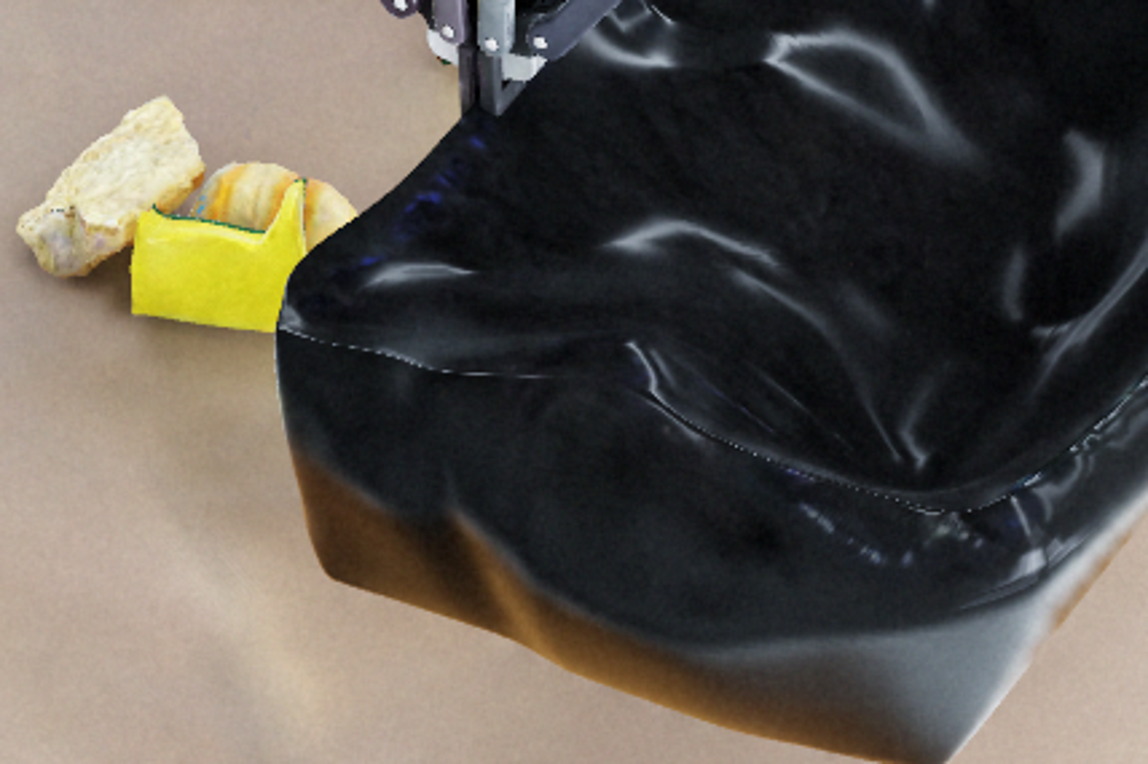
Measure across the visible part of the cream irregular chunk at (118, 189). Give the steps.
True size ≈ 8.4 cm
Edge pixels: (37, 260), (187, 130)
Size in the image = √((187 − 37)² + (260 − 130)²) = 198 px
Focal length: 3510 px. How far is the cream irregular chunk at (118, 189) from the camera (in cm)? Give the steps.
Depth = focal length × true size / size in the image = 3510 × 8.4 / 198 = 148.9 cm
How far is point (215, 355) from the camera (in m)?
1.397
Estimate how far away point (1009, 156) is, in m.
1.228
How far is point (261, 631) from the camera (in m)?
1.279
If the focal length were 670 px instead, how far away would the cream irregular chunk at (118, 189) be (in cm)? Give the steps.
Depth = focal length × true size / size in the image = 670 × 8.4 / 198 = 28.4 cm
